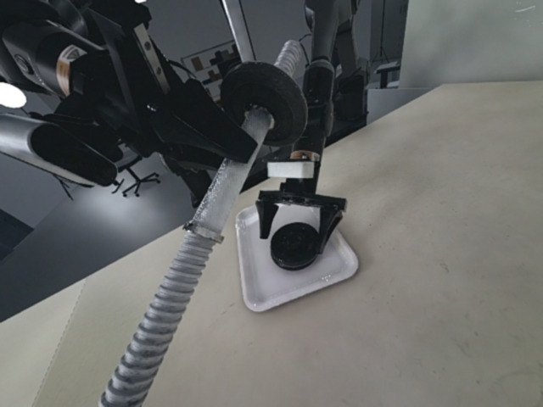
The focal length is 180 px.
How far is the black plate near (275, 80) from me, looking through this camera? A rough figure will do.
The depth is 0.15 metres.
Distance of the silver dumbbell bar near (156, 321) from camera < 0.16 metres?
Yes.
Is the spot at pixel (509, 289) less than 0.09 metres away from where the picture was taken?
No.
